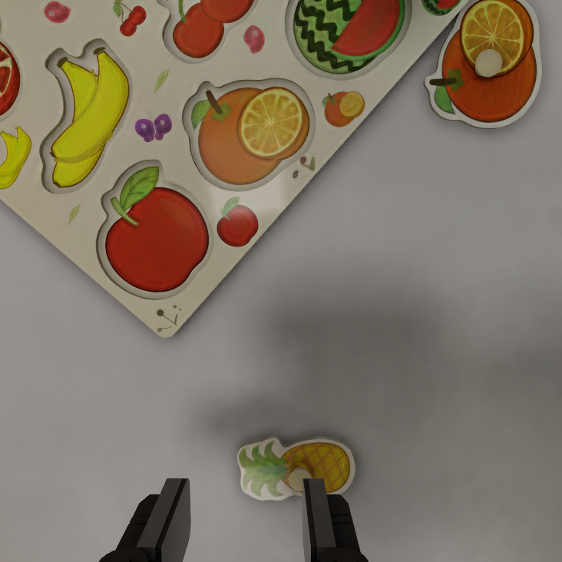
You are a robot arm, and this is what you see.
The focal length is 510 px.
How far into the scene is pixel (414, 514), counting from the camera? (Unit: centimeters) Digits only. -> 29.8
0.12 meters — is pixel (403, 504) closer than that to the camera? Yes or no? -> No
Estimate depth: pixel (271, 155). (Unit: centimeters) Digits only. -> 27.1
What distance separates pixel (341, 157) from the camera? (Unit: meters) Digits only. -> 0.272
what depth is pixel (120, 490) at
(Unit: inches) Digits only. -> 11.9
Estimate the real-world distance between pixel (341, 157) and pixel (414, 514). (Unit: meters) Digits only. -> 0.210
